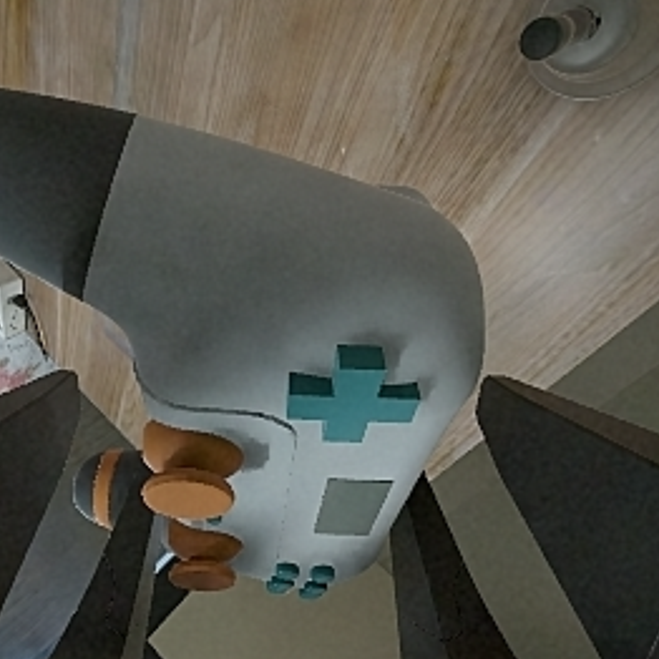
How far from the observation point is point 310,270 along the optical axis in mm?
75

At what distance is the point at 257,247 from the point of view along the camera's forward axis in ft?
0.241

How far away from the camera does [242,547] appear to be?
134mm

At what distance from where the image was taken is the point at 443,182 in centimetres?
37.1

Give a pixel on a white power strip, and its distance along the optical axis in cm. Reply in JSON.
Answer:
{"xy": [6, 290], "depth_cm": 77.4}

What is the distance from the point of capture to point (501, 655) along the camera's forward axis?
0.129 meters

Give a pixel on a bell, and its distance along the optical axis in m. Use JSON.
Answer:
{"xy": [622, 13], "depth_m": 0.247}

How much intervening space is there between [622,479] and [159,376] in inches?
2.81

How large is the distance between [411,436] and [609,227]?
0.291 meters

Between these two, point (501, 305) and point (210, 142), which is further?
point (501, 305)

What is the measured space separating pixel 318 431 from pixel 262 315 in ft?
0.093

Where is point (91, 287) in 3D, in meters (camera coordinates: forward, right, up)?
(0.078, -0.039, 0.007)

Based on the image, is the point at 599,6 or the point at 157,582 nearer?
the point at 599,6

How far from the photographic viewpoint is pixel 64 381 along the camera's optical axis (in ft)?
0.302

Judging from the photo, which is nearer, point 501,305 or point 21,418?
point 21,418

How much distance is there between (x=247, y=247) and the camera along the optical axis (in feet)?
0.240

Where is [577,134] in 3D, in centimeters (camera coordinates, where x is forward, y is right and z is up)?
(32.1, 13.5, 11.2)

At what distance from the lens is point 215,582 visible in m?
0.127
